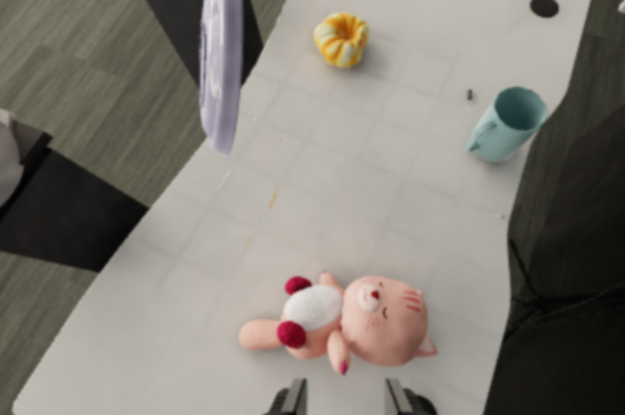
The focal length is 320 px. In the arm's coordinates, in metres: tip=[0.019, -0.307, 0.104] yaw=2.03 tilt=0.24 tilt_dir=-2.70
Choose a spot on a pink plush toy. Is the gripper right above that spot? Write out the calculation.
Pink plush toy: at (310, 331)
Where the gripper would land: (342, 361)
Gap right in the image ≈ -0.039 m
Gap up in the image ≈ 0.029 m
Image right, in the arm's axes = (cos(yaw), sin(yaw)) = (cos(2.03), sin(2.03)) = (-0.443, 0.896)
Image up, in the arm's axes = (-sin(yaw), cos(yaw)) = (-0.896, -0.443)
Move = gap right × image right + gap up × image up = -0.039 × (-0.443, 0.896) + 0.029 × (-0.896, -0.443) = (-0.009, -0.048) m
Goal = tip + move = (0.019, -0.307) + (-0.009, -0.048) = (0.010, -0.355) m
Length of the move = √((-0.009)² + (-0.048)²) = 0.049 m
Lined up (within 0.02 m)? 0.049 ≥ 0.02, so no
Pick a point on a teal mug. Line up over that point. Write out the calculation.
Teal mug: at (496, 136)
Where the gripper would land: (342, 361)
Gap right in the image ≈ 0.227 m
Gap up in the image ≈ 0.308 m
Image right, in the arm's axes = (cos(yaw), sin(yaw)) = (cos(2.03), sin(2.03)) = (-0.443, 0.896)
Image up, in the arm's axes = (-sin(yaw), cos(yaw)) = (-0.896, -0.443)
Move = gap right × image right + gap up × image up = 0.227 × (-0.443, 0.896) + 0.308 × (-0.896, -0.443) = (-0.377, 0.067) m
Goal = tip + move = (0.019, -0.307) + (-0.377, 0.067) = (-0.358, -0.240) m
Length of the move = √((-0.377)² + 0.067²) = 0.383 m
Lined up before the move (within 0.02 m)? 0.383 ≥ 0.02, so no
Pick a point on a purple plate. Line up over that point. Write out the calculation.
Purple plate: at (214, 71)
Where the gripper would land: (342, 361)
Gap right in the image ≈ -0.121 m
Gap up in the image ≈ 0.262 m
Image right, in the arm's axes = (cos(yaw), sin(yaw)) = (cos(2.03), sin(2.03)) = (-0.443, 0.896)
Image up, in the arm's axes = (-sin(yaw), cos(yaw)) = (-0.896, -0.443)
Move = gap right × image right + gap up × image up = -0.121 × (-0.443, 0.896) + 0.262 × (-0.896, -0.443) = (-0.181, -0.224) m
Goal = tip + move = (0.019, -0.307) + (-0.181, -0.224) = (-0.162, -0.531) m
Length of the move = √((-0.181)² + (-0.224)²) = 0.288 m
Lined up before the move (within 0.02 m)? 0.288 ≥ 0.02, so no
